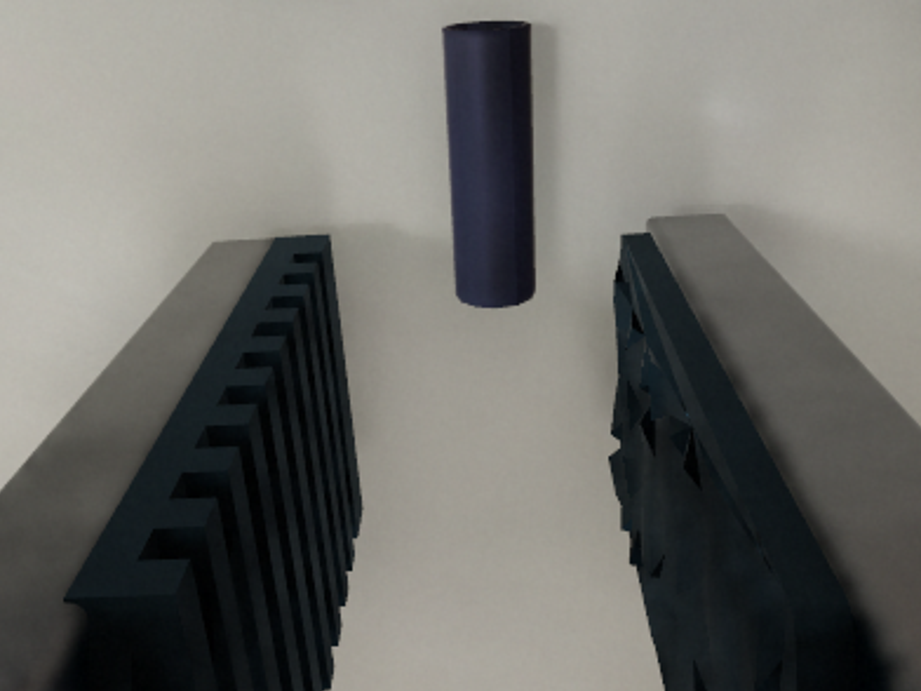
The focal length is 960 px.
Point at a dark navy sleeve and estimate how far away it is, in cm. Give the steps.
Position in the image: (475, 90)
Endpoints: (485, 21), (498, 307)
Size in the image = √((498 - 485)² + (307 - 21)²) = 286 px
Physical size ≈ 2.1 cm
Distance from the camera = focal length × physical size / size in the image = 960 × 2.1 / 286 = 7.0 cm
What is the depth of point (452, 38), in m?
0.07
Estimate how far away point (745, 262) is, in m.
0.06
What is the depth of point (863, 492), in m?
0.04
